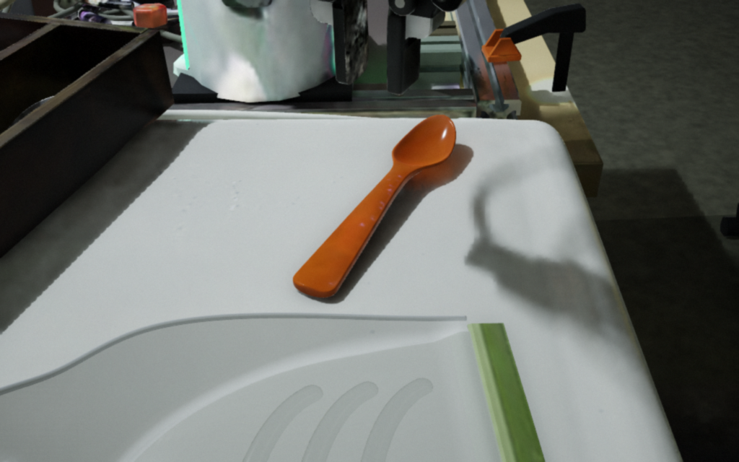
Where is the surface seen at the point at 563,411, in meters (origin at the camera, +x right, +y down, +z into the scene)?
(0.075, 0.070, 0.286)

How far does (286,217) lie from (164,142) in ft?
0.373

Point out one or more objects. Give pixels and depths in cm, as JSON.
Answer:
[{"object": "orange spoon", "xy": [357, 229], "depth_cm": 36.6}]

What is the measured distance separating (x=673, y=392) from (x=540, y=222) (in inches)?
49.82

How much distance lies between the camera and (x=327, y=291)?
1.102 feet

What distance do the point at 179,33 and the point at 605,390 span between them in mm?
655

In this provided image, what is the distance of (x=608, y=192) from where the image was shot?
2.053m

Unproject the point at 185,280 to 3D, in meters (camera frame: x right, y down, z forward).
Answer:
(-0.087, 0.023, 0.352)

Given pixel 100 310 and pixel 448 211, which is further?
pixel 448 211

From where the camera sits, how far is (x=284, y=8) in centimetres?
64.7

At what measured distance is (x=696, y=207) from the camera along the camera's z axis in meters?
1.986

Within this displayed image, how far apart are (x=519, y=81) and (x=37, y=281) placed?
1.881ft

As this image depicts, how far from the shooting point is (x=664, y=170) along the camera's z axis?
7.009 ft

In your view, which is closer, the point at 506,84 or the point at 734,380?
the point at 506,84

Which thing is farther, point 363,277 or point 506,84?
point 506,84

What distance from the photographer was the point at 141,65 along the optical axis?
17.93 inches

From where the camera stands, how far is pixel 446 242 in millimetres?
370

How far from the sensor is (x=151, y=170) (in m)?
0.432
